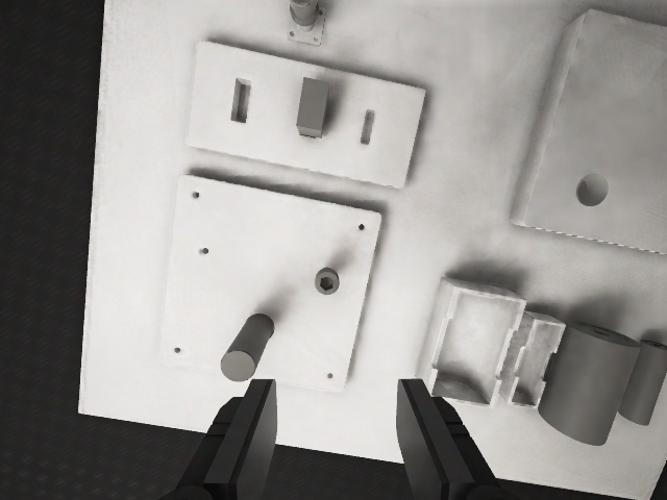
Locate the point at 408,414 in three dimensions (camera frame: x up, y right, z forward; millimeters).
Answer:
(-46, 21, 84)

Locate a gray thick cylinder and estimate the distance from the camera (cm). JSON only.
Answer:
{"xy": [596, 378], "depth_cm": 15.9}

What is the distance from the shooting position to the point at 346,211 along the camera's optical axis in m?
0.163

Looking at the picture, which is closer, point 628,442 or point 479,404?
point 479,404

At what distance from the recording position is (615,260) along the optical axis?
0.179 m

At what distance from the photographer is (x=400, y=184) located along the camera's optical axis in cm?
16.1

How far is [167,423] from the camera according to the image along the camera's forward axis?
192mm

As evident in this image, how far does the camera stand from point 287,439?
19.5cm

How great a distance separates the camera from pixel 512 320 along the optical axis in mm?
166

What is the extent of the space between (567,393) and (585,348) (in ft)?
0.090

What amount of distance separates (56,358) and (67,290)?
4.7 centimetres

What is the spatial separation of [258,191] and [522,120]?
0.148 m

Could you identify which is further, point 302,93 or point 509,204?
point 509,204

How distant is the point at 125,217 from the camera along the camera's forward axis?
0.556ft

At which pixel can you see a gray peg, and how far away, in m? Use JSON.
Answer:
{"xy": [246, 361], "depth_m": 0.132}

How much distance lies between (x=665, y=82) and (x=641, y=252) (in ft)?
0.298

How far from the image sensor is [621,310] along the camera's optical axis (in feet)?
0.606

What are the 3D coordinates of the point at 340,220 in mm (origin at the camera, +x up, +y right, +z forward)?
(16, 4, 164)

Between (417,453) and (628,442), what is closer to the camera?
(417,453)
